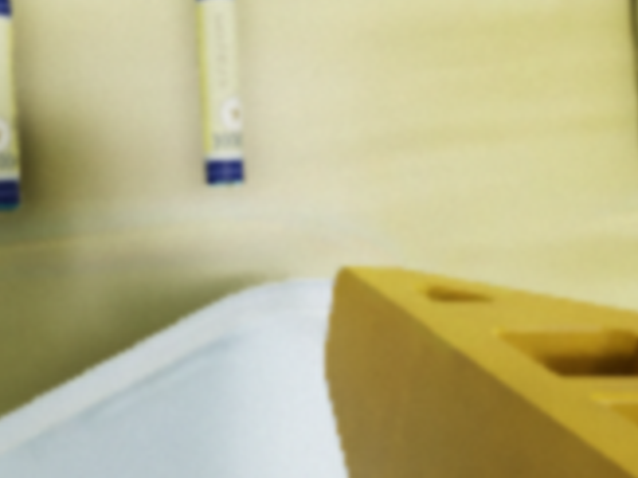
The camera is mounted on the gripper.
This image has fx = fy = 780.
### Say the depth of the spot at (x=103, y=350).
20.2 centimetres

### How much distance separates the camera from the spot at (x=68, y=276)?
19.9 centimetres

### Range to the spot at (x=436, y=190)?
22.5 centimetres

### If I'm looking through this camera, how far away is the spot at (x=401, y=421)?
6.8 centimetres

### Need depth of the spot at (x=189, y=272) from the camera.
20.8 centimetres

